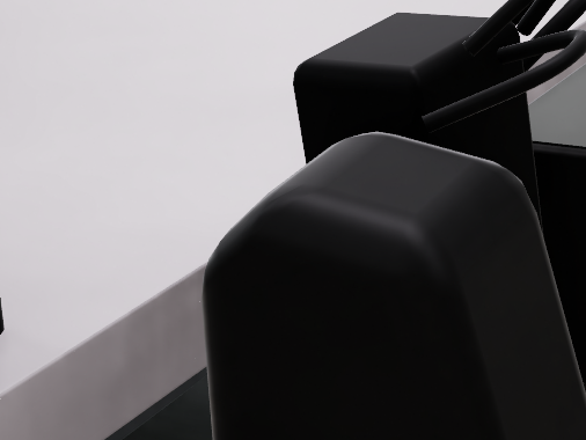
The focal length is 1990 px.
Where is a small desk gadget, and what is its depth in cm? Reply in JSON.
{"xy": [314, 313], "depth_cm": 35.6}
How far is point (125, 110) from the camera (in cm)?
56.7
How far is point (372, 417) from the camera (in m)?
0.36
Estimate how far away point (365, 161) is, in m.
0.37
